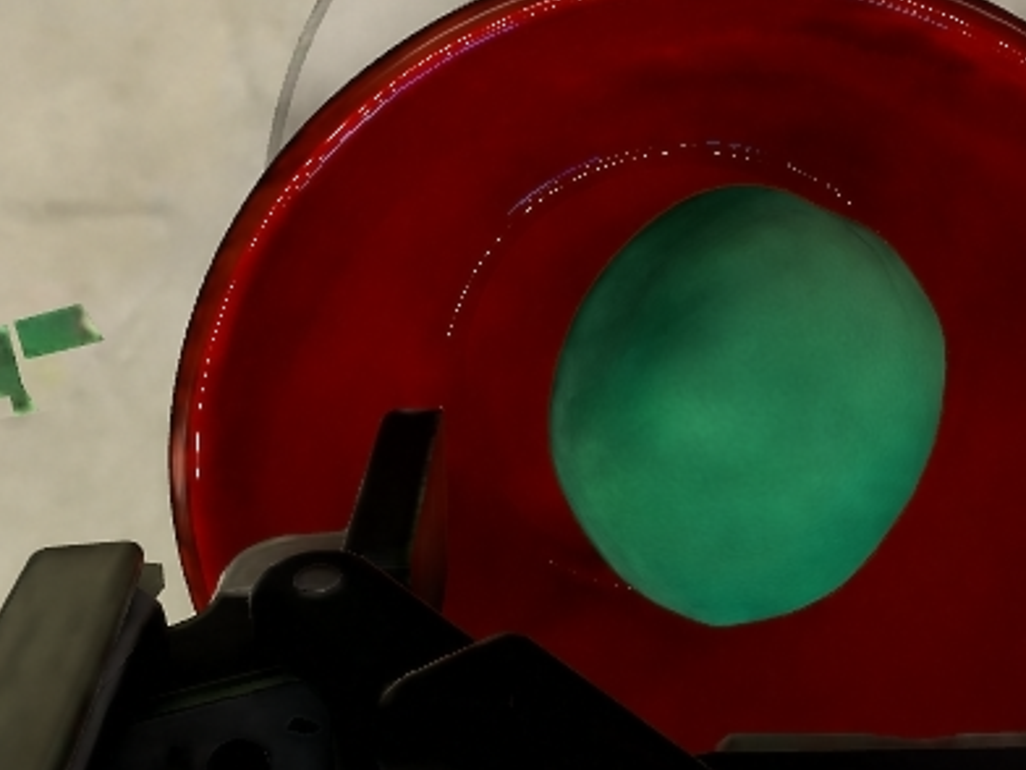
With the gripper opened to 1 inch, will the green ball fit between the fingers?
A. Yes
B. No
-> B
How far is the green ball from where the picture was taken?
A. 1.0 inches
B. 3.7 inches
C. 1.9 inches
D. 6.9 inches
-> D
